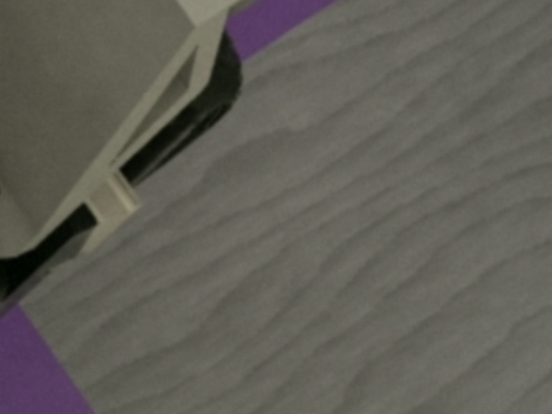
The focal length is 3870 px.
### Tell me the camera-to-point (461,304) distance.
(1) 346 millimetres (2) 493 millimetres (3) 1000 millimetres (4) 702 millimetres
(2)

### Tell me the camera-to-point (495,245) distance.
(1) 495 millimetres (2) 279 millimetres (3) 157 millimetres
(1)

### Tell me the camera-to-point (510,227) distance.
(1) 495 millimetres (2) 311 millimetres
(1)

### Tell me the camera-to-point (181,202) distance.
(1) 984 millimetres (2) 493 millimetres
(2)

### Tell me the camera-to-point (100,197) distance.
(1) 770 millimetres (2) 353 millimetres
(2)

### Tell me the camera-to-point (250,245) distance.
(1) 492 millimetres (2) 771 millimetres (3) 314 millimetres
(1)

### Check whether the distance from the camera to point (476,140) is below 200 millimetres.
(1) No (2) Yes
(1)

